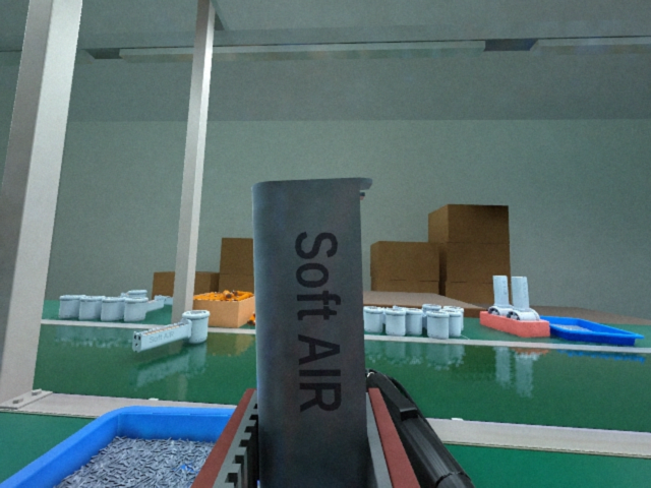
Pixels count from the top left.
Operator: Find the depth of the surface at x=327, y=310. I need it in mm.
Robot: 62
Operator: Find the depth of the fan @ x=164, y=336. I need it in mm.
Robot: 475
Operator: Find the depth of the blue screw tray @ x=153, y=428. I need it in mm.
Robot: 238
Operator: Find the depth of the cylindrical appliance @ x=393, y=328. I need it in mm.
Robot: 632
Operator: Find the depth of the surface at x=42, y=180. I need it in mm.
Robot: 325
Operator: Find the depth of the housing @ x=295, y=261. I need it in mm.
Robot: 63
